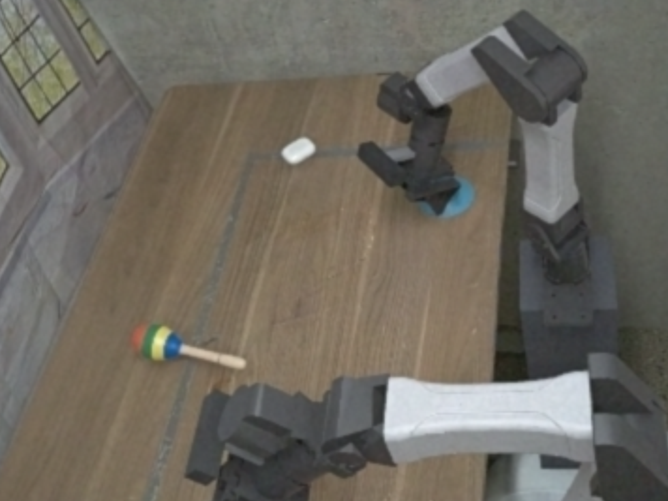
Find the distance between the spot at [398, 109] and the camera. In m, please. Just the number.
1.49
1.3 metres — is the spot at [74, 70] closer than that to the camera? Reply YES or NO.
NO
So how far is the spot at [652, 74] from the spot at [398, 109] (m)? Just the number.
0.59
